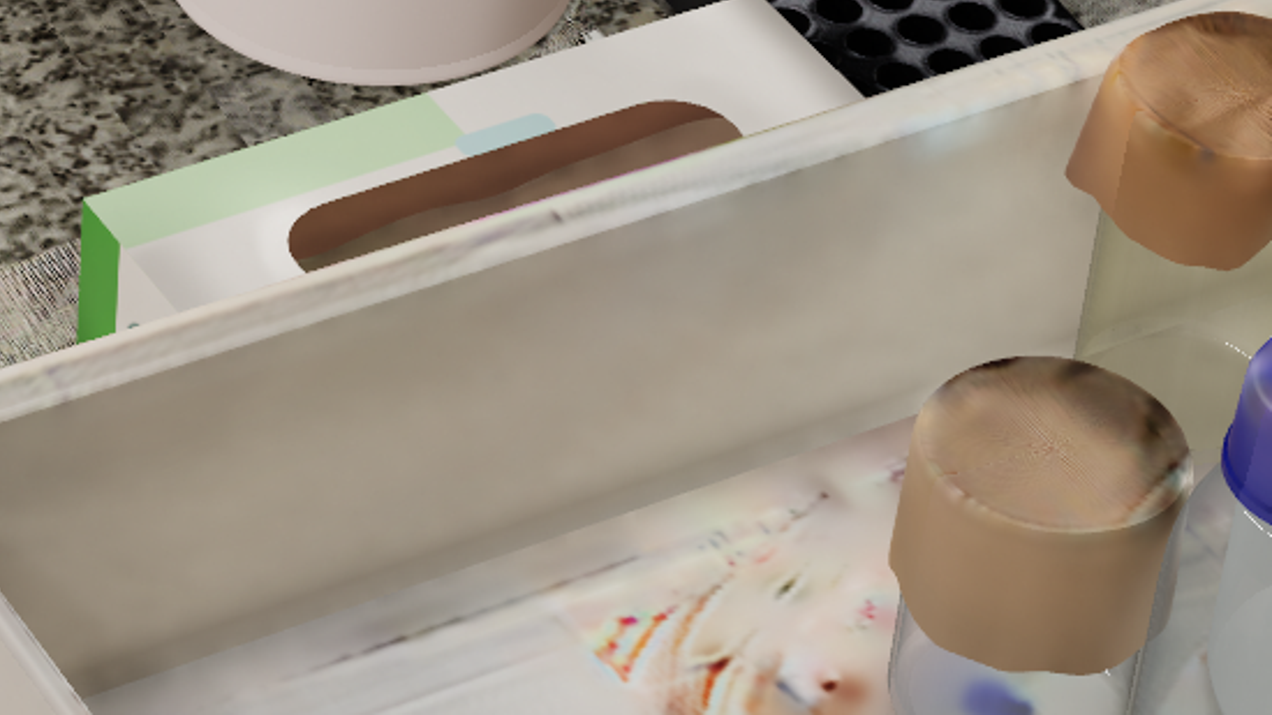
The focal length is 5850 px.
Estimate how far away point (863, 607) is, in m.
1.543
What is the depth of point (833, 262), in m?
1.569
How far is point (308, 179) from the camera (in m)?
1.589
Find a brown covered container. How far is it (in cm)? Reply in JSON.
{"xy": [1060, 517], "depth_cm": 144.1}
